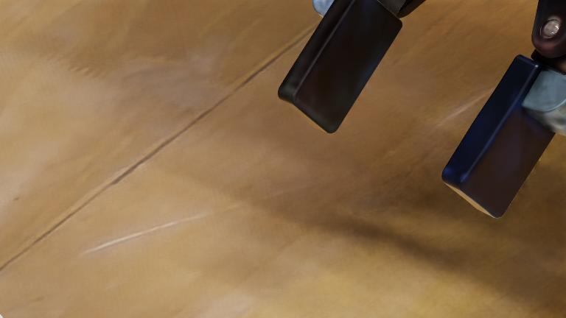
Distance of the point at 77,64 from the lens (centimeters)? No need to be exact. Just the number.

71

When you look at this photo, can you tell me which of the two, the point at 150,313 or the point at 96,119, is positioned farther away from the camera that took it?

point at 96,119

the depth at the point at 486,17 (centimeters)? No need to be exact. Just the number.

76

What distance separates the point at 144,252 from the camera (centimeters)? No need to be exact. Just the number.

61

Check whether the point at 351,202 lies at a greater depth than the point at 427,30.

nope

